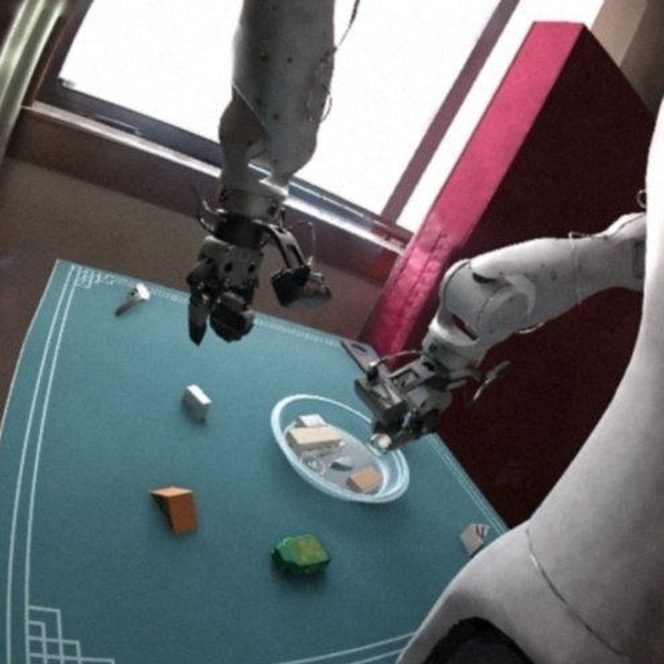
**Question:** Relative to the camera, is the light wooden block located at (299, 440) nearer than the orange triangle block located at (176, 511)?
**Answer:** nope

**Question:** How far does pixel (171, 407) lie from the point of view of this shot (cm)?
**Answer:** roughly 58.4cm

**Question:** depth from camera for the green case located at (306, 551)
(in cm)
**Answer:** roughly 45.3cm

